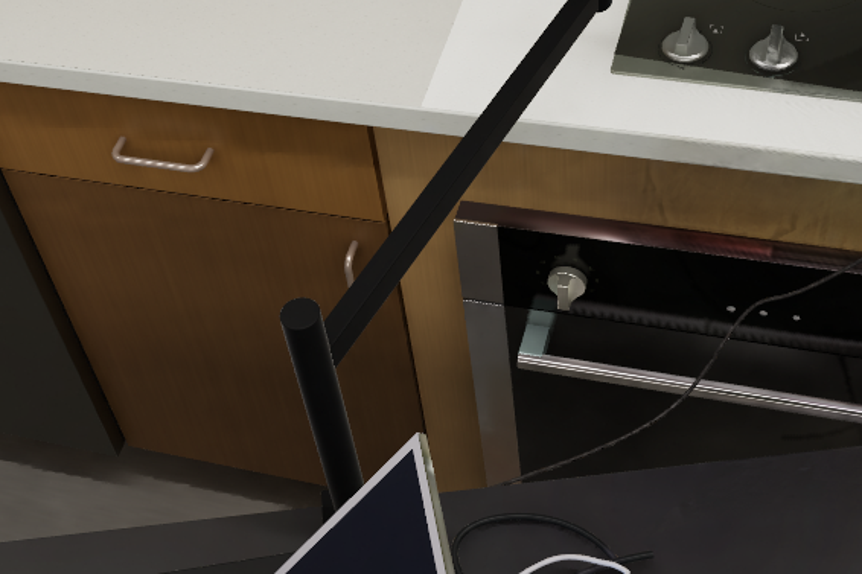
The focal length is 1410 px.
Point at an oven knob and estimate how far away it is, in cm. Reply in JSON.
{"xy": [561, 283], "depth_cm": 136.4}
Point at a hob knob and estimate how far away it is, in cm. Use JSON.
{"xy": [769, 47], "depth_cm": 124.7}
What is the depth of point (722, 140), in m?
1.22
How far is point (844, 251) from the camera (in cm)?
128.9
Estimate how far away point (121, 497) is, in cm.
210.0
